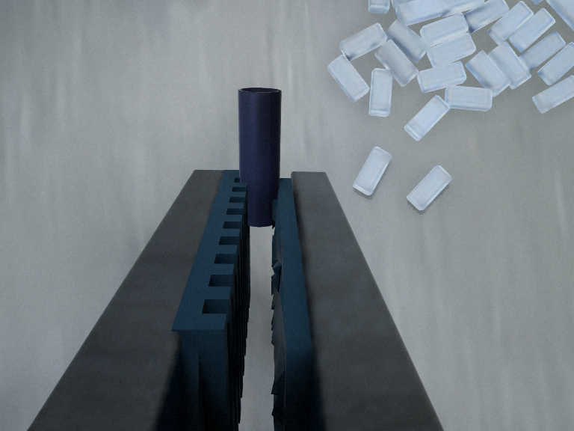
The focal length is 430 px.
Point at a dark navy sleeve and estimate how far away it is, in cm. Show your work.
Location: (261, 107)
Endpoints: (259, 87), (259, 227)
Span in the image = 227 - 87 = 140 px
Real span ~ 2.1 cm
Depth = focal length * real span / span in the image = 430 * 2.1 / 140 = 6.5 cm
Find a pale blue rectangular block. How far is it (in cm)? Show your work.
Location: (371, 41)
Endpoints: (342, 52), (384, 31)
Span in the image = sqrt((384 - 342)**2 + (52 - 31)**2) = 47 px
Real span ~ 1.3 cm
Depth = focal length * real span / span in the image = 430 * 1.3 / 47 = 11.9 cm
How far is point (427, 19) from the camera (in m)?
0.124
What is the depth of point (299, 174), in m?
0.069
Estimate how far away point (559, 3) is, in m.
0.124
